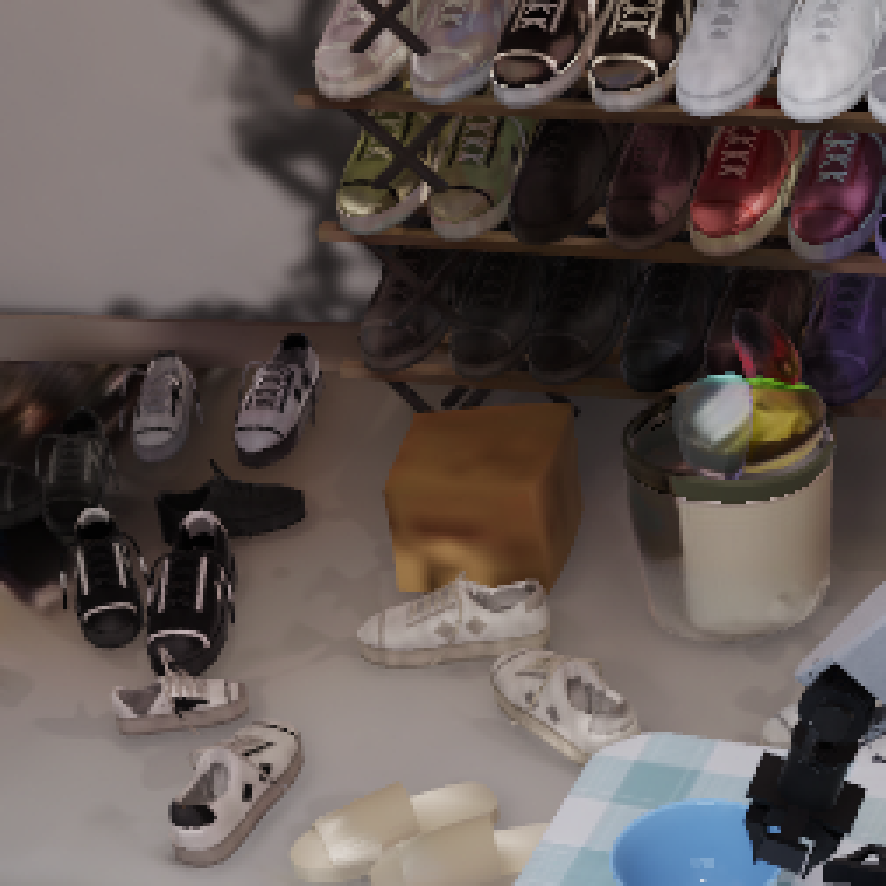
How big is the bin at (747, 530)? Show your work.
Actual size ≈ 34.3 cm
Edges: (730, 375), (730, 640)
Size in pixels = 640 - 375 = 265 px
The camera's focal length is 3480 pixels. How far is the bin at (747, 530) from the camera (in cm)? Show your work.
Distance = focal length · actual size / size in pixels = 3480 · 34.3 / 265 = 450.4 cm
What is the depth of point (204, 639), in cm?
459.1
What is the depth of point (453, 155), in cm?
457.0
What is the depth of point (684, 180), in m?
4.46
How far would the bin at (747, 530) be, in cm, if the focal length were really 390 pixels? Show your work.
Distance = focal length · actual size / size in pixels = 390 · 34.3 / 265 = 50.5 cm
